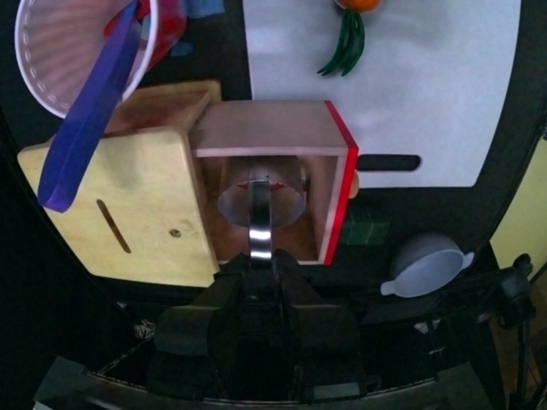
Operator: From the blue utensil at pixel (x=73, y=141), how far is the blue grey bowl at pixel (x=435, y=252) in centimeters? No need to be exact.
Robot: Approx. 36 centimetres.
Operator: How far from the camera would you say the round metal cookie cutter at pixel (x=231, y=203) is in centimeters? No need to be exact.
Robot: Approx. 18 centimetres.
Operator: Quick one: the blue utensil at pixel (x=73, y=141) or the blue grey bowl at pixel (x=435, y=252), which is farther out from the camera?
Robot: The blue grey bowl.
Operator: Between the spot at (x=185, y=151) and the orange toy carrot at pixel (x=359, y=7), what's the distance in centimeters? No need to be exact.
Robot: Approx. 15 centimetres.
